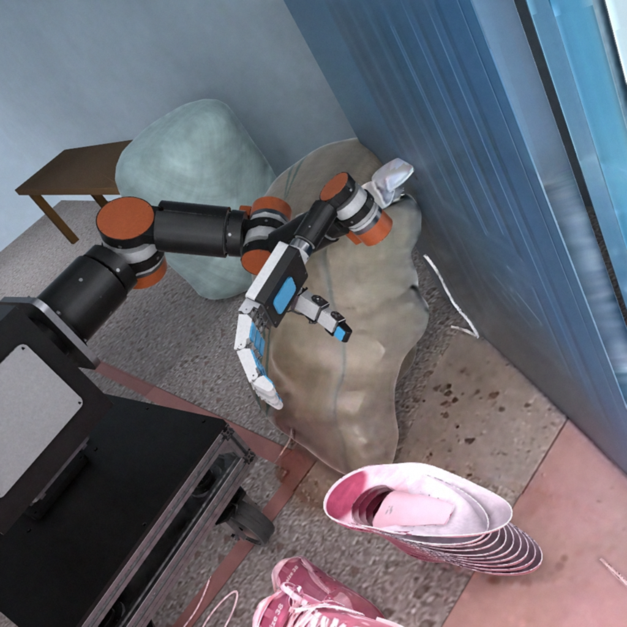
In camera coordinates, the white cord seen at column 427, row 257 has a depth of 160 centimeters.
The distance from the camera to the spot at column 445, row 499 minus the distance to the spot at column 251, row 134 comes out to -163 centimeters.
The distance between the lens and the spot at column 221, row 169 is 227 centimeters.
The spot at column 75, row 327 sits 131 centimeters from the camera.
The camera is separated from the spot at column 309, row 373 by 159 centimeters.
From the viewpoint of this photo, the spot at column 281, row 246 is 110 centimeters away.
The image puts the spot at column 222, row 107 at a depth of 236 centimeters.
